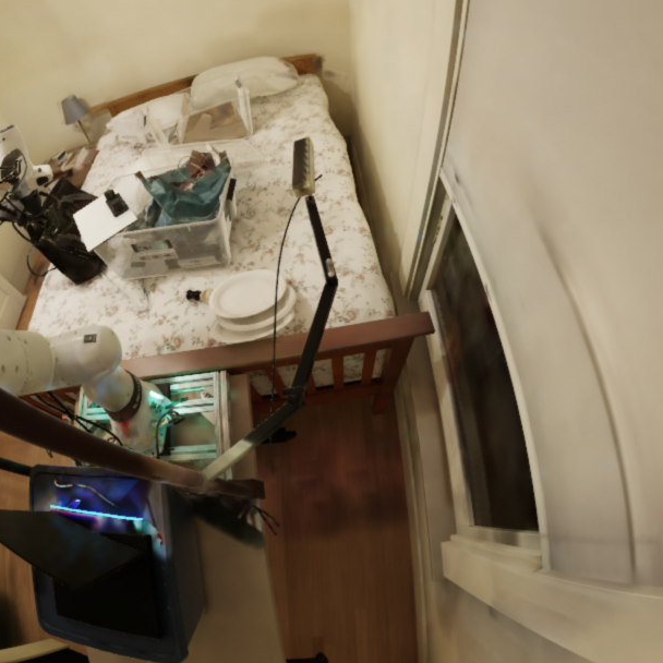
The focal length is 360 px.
Between the laptop at column 86, row 580 and the clear plastic bin at column 134, row 264, the nearer to the camera turns out to be the laptop.
The teal bag at column 199, row 183 and point column 182, row 433 differ in depth, and the closer of them is point column 182, row 433.
Weighing point column 599, row 414 against point column 431, row 350 for camera distance, the nearer is point column 599, row 414.
Point column 40, row 234 is at a depth of 104.3 cm.
